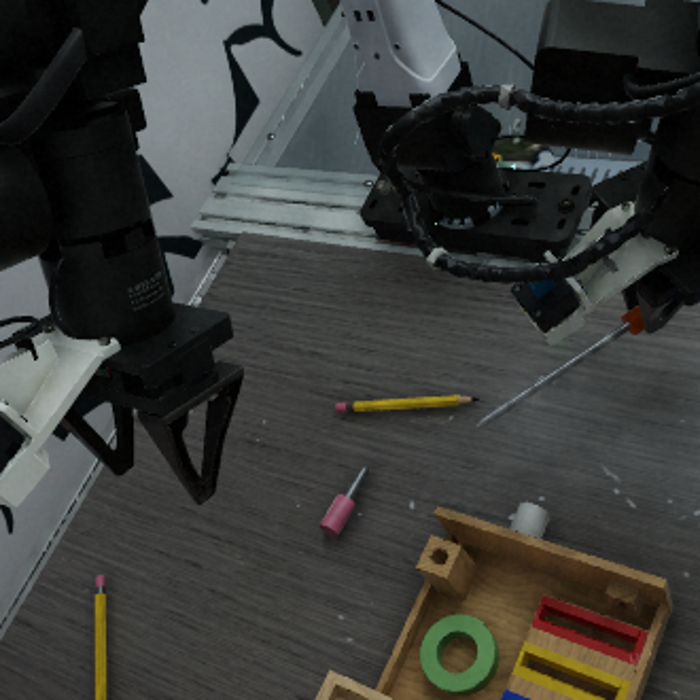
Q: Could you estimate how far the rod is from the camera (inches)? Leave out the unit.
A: 24.0
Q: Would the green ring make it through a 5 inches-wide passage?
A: yes
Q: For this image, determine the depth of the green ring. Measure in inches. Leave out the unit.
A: 22.9
